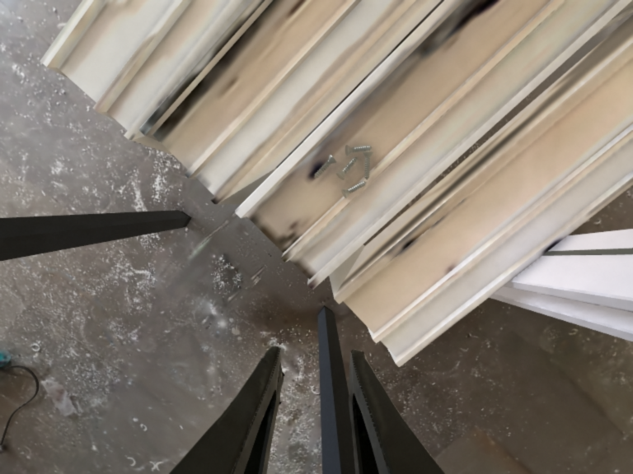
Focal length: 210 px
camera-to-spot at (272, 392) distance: 7.3 cm
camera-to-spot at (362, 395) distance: 6.6 cm
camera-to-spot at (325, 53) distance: 15.0 cm
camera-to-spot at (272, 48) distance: 14.9 cm
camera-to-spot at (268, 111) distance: 15.5 cm
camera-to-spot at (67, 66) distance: 15.1 cm
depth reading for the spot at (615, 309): 12.7 cm
